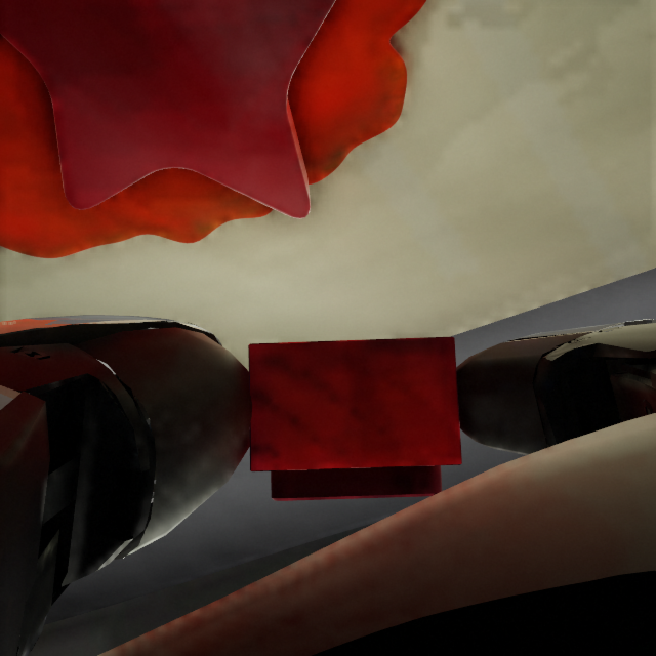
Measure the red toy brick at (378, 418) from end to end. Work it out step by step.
True size ≈ 3.2 cm
Endpoints: (250, 423), (458, 415)
Size in pixels = √((458 − 250)² + (423 − 415)²) = 208 px
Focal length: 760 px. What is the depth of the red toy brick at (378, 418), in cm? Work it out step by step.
Depth = focal length × true size / size in pixels = 760 × 3.2 / 208 = 11.7 cm
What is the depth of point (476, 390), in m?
0.111
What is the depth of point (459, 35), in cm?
13.3
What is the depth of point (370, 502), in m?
0.265
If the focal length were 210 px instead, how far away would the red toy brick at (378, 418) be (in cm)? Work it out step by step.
Depth = focal length × true size / size in pixels = 210 × 3.2 / 208 = 3.2 cm
